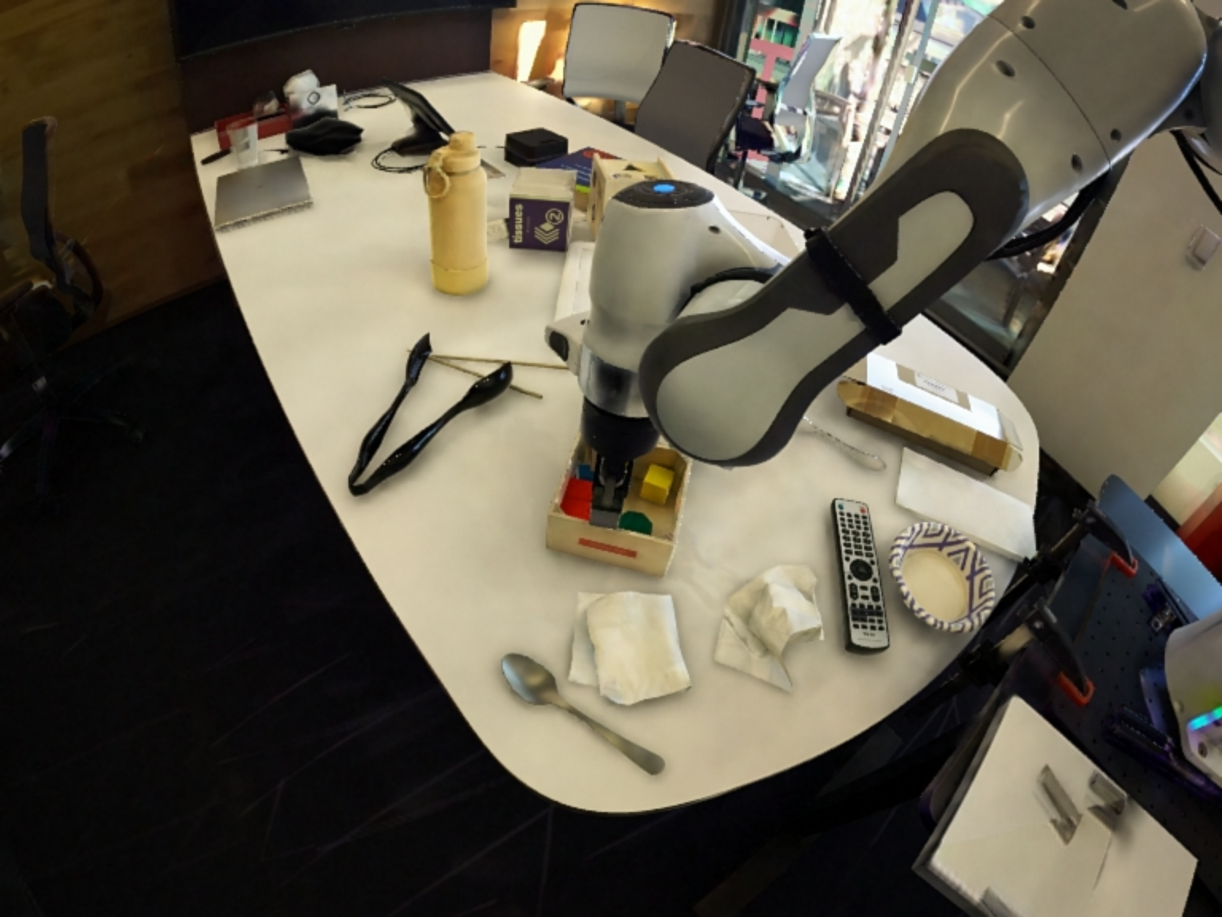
Looking at the paper towel at x=607, y=647, how wide is it?
Answer:
approximately 10.2 centimeters
From the camera's point of view, is the paper towel at x=607, y=647 or the water bottle at x=460, y=252 farther away?
Answer:
the water bottle
Camera distance of the silver laptop?
Answer:
approximately 112.8 centimeters
